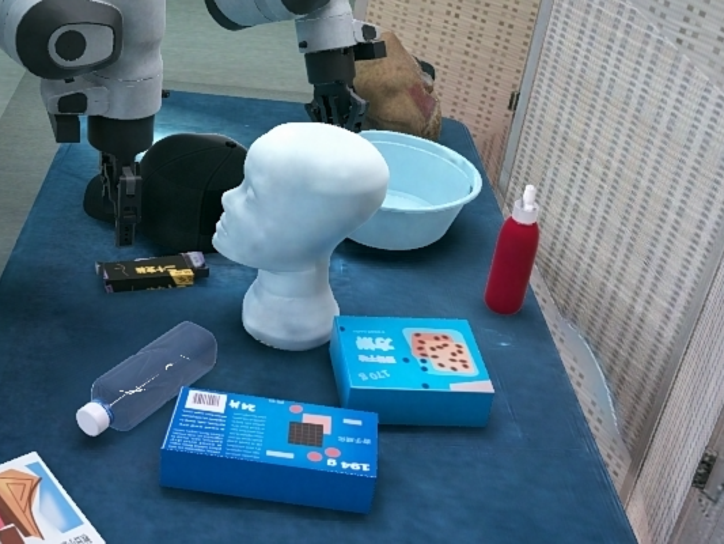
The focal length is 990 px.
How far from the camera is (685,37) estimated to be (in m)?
1.391

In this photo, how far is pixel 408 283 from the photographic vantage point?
4.504 feet

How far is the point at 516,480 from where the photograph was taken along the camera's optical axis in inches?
41.86

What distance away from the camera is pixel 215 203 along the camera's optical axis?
4.363 ft

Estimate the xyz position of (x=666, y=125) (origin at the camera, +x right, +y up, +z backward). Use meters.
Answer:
(0.442, 0.212, -1.442)

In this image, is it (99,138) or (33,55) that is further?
(99,138)

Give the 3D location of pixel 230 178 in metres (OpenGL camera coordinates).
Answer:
(-0.178, 0.125, -1.335)

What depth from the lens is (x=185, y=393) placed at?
1.036 m

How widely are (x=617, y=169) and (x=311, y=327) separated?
610 mm

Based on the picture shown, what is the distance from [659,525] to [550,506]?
0.182m

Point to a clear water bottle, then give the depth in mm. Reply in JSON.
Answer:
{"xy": [167, 376], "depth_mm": 1063}

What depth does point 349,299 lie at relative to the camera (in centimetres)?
131.9

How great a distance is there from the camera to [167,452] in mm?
964

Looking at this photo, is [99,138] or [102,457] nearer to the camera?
[102,457]

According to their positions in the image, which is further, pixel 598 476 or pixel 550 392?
pixel 550 392

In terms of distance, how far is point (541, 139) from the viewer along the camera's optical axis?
1.691 meters

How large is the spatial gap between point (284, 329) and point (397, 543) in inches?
12.92

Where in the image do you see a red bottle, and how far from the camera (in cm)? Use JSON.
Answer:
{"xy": [515, 276], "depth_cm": 130.1}

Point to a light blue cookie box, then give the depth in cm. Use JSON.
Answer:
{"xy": [427, 358], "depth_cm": 114.2}

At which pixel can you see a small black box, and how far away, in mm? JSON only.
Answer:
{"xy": [156, 279], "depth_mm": 1271}

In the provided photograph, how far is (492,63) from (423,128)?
645 millimetres
